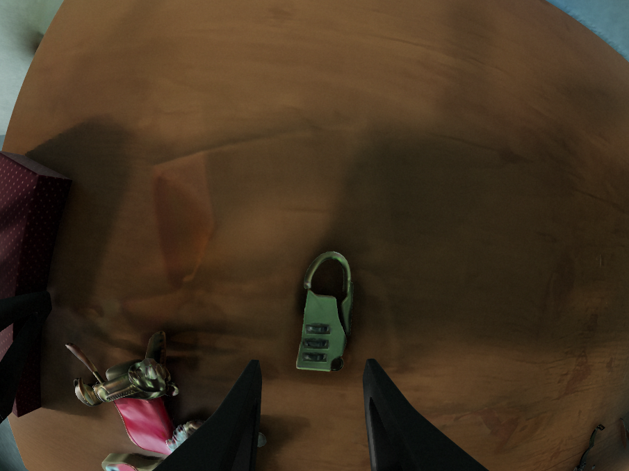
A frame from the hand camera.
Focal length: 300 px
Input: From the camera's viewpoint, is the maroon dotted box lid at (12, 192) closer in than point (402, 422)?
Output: No.
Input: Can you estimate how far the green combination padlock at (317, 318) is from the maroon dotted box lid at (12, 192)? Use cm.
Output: That's roughly 19.0 centimeters.
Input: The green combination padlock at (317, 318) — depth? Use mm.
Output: Approximately 128 millimeters.
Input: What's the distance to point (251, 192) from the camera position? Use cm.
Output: Depth: 13.8 centimeters.
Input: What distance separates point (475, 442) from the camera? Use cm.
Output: Depth: 14.0 centimeters.
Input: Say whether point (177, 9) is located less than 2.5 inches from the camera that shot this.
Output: No.
